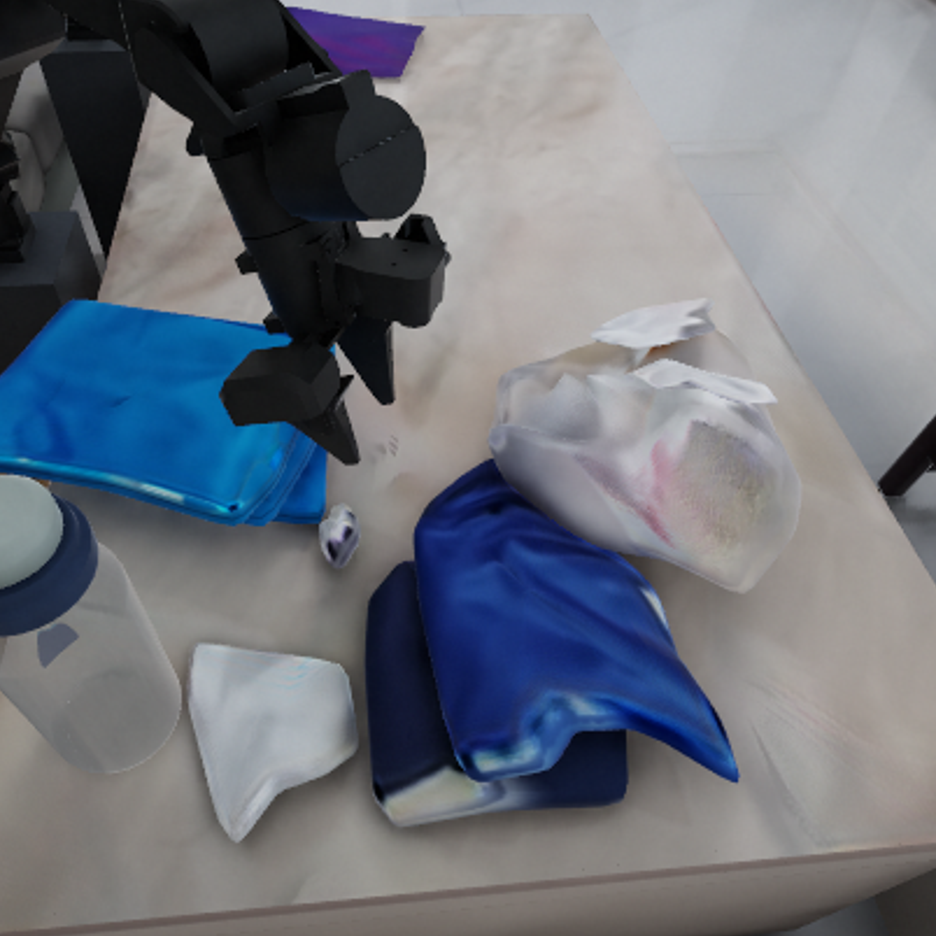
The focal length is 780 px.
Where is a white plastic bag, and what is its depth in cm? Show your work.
Position in the image: (648, 464)
Opposite edges: (550, 519), (767, 412)
Apparent size = √((767 − 550)² + (519 − 412)²) = 242 px
Real size ≈ 17.1 cm
Distance from the camera = focal length × real size / apparent size = 780 × 17.1 / 242 = 55.1 cm
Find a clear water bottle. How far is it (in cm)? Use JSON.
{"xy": [96, 688], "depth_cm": 41.3}
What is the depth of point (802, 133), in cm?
196.5
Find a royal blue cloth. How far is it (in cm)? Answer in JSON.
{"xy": [550, 625], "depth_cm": 49.3}
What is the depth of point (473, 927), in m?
0.604
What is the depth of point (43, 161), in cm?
131.7
